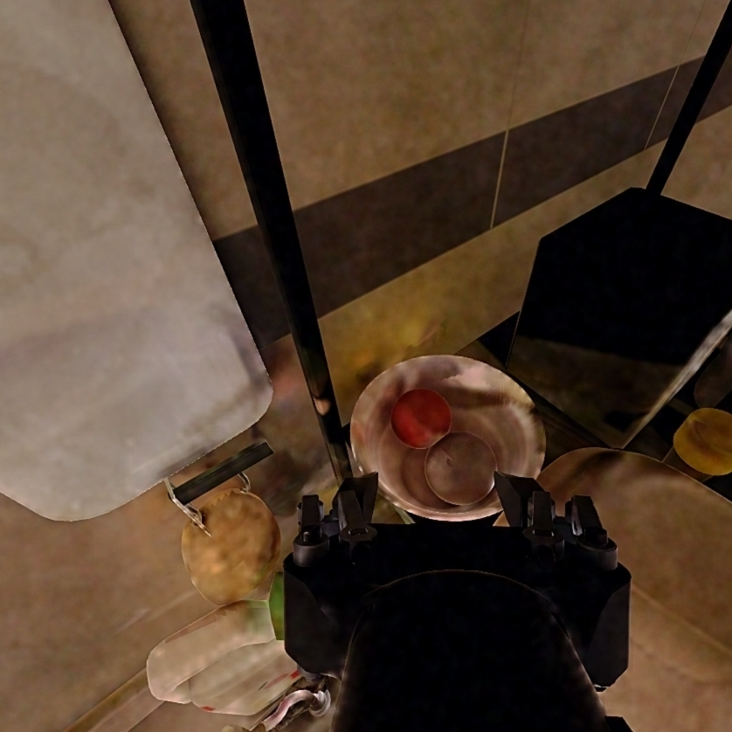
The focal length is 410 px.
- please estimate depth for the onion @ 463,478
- 285 mm.
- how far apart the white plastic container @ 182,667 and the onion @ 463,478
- 277 mm.
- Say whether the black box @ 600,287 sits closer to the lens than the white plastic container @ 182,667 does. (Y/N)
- Y.
